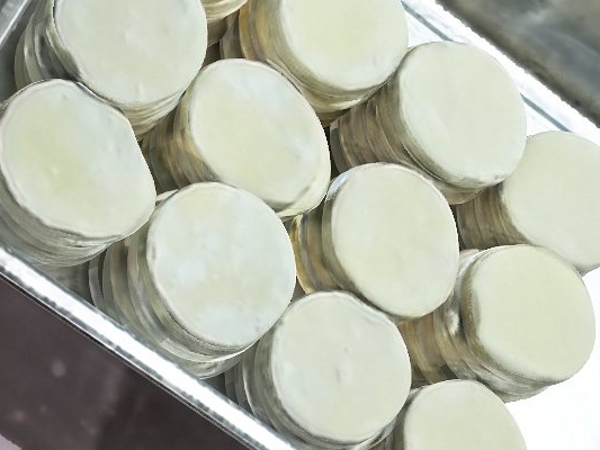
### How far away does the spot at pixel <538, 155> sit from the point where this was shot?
118.7 centimetres.

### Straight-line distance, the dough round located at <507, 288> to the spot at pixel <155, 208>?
17.5 centimetres.

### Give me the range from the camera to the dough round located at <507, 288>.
114.1 centimetres.

